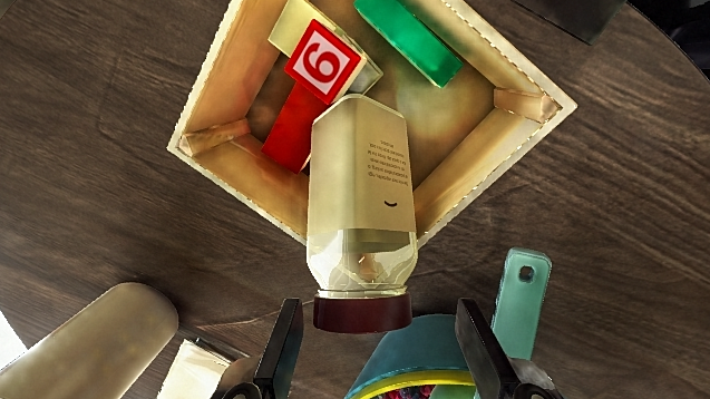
the green block at x=404, y=27 lateral position vs fingertips (centimeters; positive means right):
1.2
the tall cream container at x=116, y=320 distance to camera (centimeters):
22.5
the number block at x=317, y=61 or the surface at x=579, y=304 nearest fingertips:
number block at x=317, y=61
the tall cream container left or right of hand:
left
hand-cam up/down offset from the gripper axis to the green block at x=404, y=27 (centimeters; count up as positive):
12.7
side shift to align with the surface at x=575, y=265 (centimeters; use signs: + is right):
15.0
Gripper-view vertical move to the tall cream container:
down
